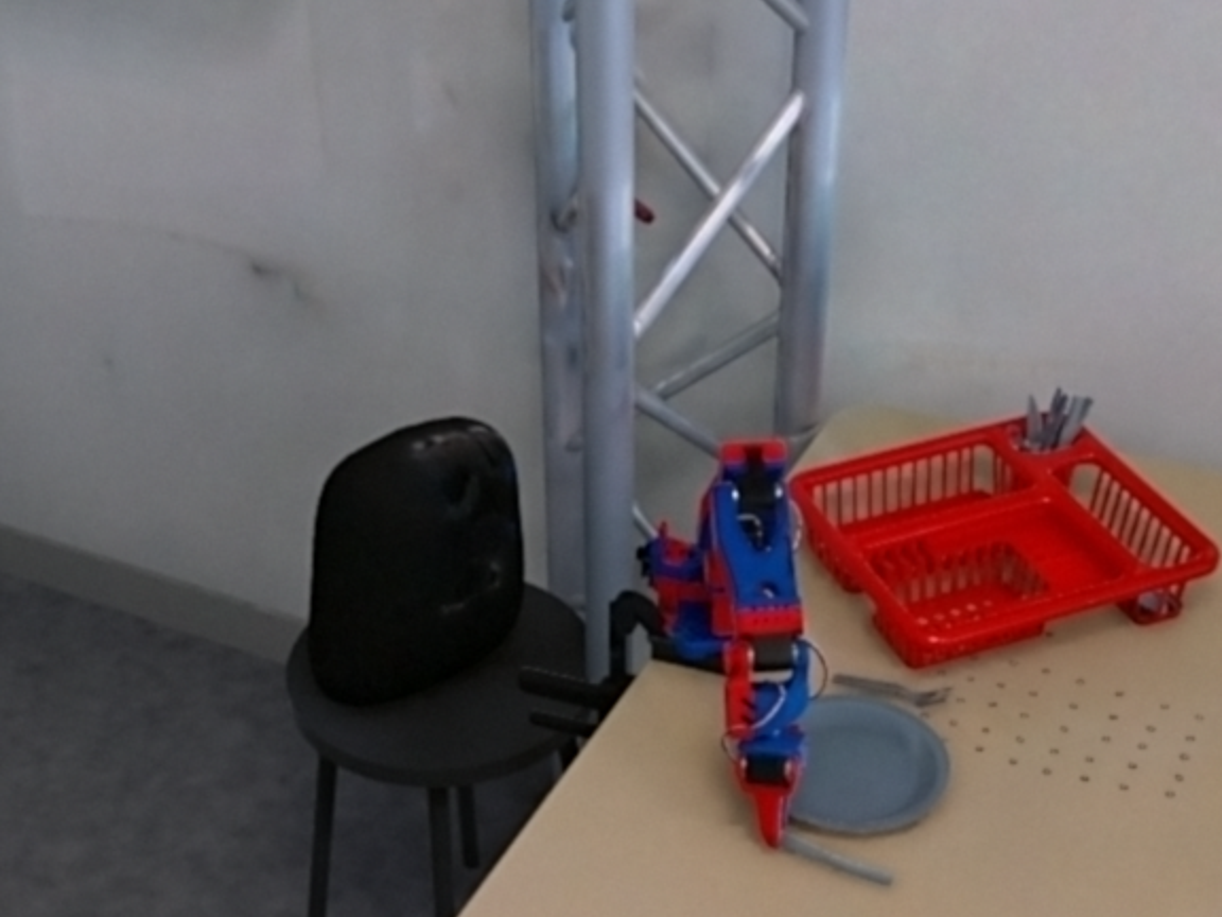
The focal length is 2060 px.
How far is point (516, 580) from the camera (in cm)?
211.6
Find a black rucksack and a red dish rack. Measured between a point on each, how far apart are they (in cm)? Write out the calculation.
Black rucksack: at (385, 514), depth ≈ 199.6 cm
Red dish rack: at (1032, 529), depth ≈ 187.1 cm
Offset across the image ≈ 59.0 cm
Depth offset = 199.6 − 187.1 = 12.5 cm
Straight-line distance = √(offset across the image² + depth offset²) = √(59.0² + 12.5²) = 60.3 cm
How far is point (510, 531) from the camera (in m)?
2.063
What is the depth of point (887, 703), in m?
1.755
